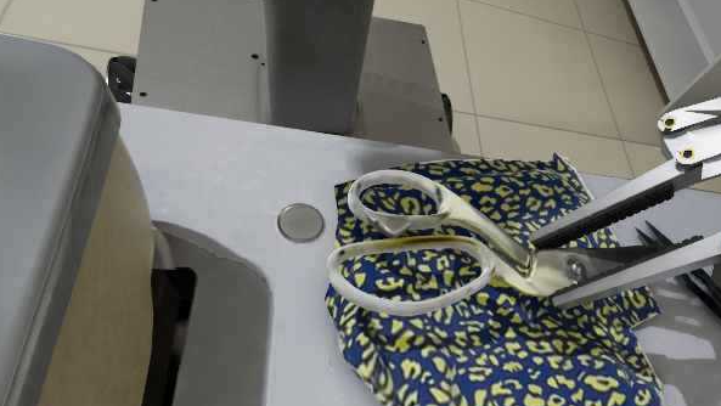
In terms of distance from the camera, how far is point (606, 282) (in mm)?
175

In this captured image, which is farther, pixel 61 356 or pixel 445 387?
pixel 445 387

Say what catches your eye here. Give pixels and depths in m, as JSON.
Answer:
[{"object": "metal disc", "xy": [304, 229], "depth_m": 0.254}, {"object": "scissors", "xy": [562, 274], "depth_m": 0.199}]

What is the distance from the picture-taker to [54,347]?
0.431 ft

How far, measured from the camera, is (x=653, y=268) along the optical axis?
163 millimetres

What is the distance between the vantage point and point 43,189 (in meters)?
0.14

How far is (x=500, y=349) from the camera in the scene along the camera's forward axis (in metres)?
0.22

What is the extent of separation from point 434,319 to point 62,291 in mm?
146

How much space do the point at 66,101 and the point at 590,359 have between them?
0.25 m

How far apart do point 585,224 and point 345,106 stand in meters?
0.61

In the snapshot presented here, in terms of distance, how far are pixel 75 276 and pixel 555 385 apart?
217 millimetres

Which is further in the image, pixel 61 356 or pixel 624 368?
pixel 624 368

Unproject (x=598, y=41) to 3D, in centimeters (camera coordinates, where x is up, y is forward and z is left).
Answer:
(71.8, 175.7, -108.0)

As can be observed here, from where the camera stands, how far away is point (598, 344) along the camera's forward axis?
21.9 centimetres

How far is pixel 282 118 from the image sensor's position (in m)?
0.79

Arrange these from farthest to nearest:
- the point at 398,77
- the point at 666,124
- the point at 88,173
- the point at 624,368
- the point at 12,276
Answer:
1. the point at 398,77
2. the point at 624,368
3. the point at 666,124
4. the point at 88,173
5. the point at 12,276

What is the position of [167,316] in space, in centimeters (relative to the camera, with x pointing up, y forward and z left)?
(-6.2, 24.7, 9.4)

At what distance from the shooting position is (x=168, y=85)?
0.84 meters
